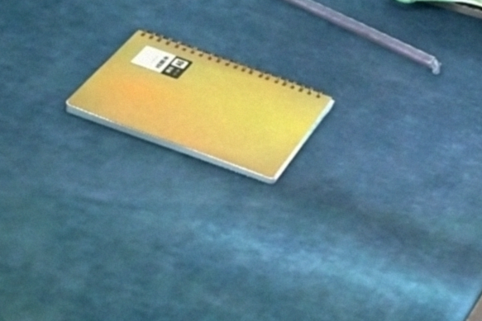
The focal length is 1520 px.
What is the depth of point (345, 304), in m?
1.24
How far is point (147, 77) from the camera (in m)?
1.45
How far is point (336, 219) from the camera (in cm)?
133.5
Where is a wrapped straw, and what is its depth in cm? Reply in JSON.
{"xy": [322, 9], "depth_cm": 161.3}
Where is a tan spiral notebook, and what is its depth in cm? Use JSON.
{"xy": [254, 102], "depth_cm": 144.6}
